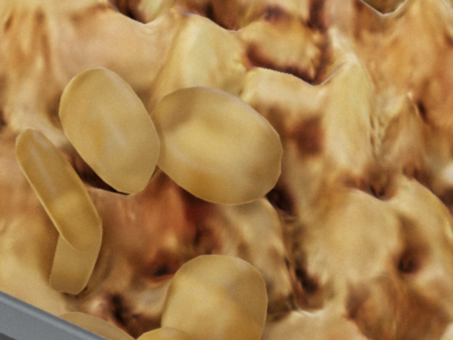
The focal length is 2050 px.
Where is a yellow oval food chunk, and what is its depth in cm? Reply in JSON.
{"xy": [224, 310], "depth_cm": 50.4}
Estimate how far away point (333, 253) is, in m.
0.523
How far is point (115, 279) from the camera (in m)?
0.523
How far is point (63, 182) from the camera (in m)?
0.493
